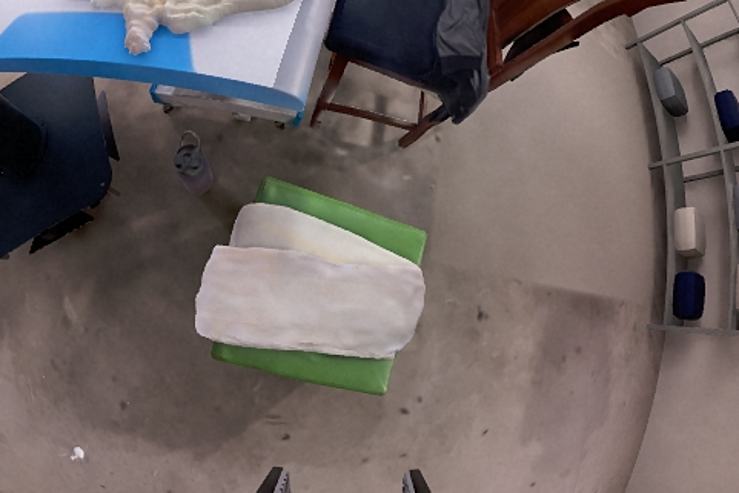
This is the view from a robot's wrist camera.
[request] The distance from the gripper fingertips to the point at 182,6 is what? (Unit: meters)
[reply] It's 0.438 m.
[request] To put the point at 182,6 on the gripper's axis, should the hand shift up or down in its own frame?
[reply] You'd move up.
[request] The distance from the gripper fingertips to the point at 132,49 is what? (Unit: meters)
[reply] It's 0.414 m.
